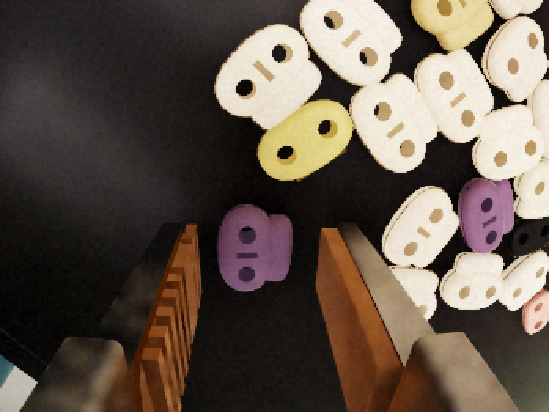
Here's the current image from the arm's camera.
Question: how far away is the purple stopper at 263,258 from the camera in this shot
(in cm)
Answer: About 7.8 centimetres.

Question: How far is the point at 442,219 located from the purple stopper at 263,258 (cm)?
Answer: About 4.1 centimetres.

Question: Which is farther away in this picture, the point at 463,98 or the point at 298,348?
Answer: The point at 298,348.

